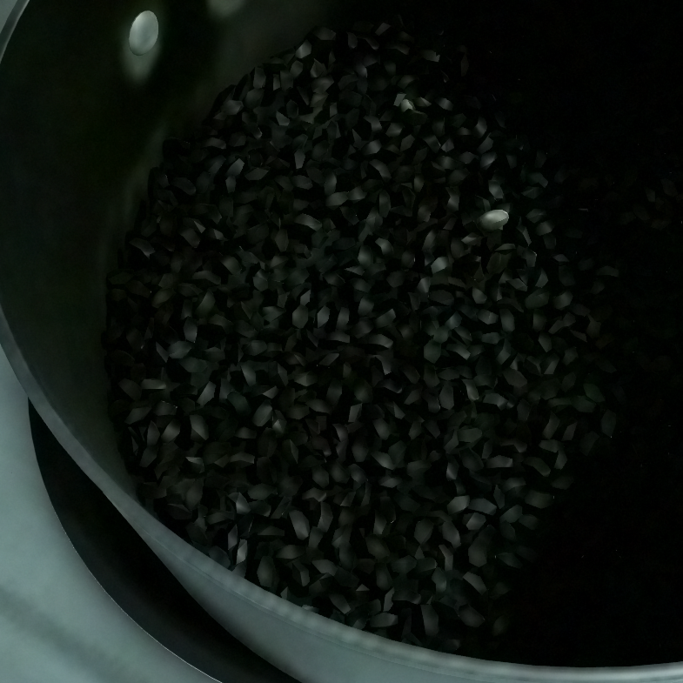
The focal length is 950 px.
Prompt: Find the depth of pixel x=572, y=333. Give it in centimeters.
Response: 27.3 cm

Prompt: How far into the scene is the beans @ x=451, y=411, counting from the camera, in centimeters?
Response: 27.0 cm

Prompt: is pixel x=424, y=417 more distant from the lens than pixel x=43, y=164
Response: yes

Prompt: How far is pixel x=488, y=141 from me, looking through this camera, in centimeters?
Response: 29.6 cm

